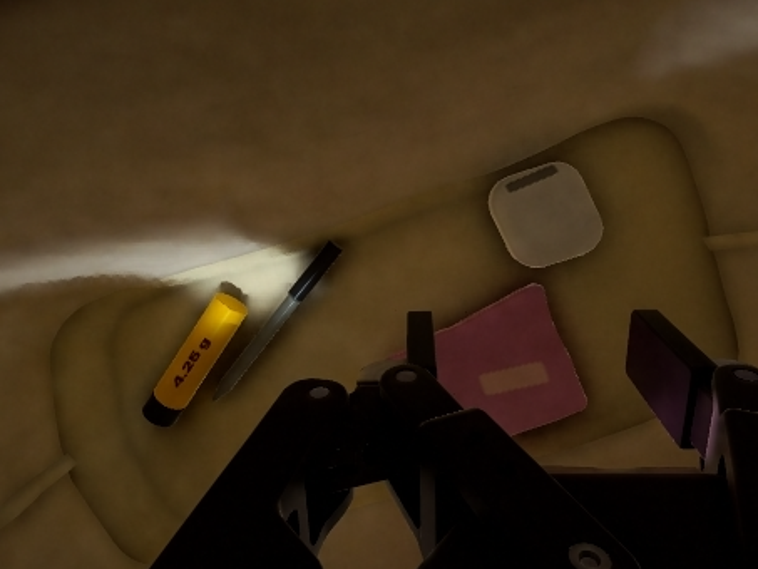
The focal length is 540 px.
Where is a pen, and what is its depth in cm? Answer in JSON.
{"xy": [230, 382], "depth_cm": 24.5}
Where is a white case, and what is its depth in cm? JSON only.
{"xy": [536, 210], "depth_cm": 21.7}
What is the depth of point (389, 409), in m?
0.116
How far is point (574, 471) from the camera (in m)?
0.092
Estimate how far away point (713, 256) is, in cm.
23.3
